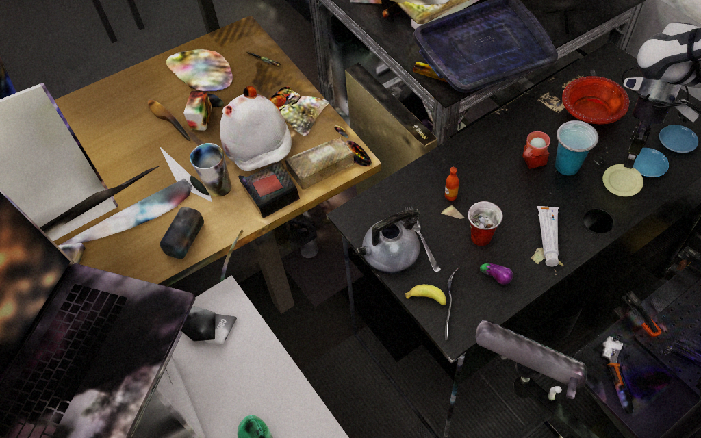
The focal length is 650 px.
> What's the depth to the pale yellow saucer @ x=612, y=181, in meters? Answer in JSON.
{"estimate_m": 1.65}
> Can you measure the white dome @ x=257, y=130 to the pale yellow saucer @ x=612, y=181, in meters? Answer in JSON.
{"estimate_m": 0.90}
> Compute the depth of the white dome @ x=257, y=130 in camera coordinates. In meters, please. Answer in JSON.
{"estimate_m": 1.64}
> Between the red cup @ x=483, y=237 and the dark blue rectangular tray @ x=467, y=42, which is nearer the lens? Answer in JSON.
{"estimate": "red cup"}
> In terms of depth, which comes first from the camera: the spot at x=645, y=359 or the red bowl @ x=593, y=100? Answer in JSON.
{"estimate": "spot at x=645, y=359"}
